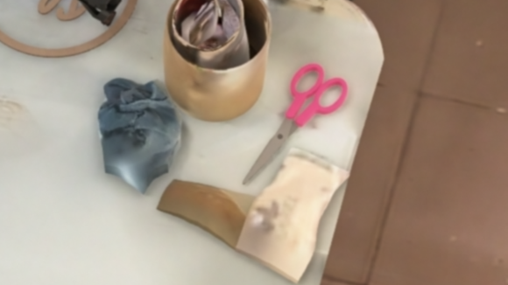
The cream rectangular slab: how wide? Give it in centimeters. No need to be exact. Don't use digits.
Seven centimetres.

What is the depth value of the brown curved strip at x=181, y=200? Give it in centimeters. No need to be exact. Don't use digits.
Three hundred forty centimetres.

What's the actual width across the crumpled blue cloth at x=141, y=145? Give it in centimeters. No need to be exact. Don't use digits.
Nine centimetres.

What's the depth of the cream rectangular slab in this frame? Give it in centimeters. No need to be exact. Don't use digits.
Three hundred thirty-eight centimetres.

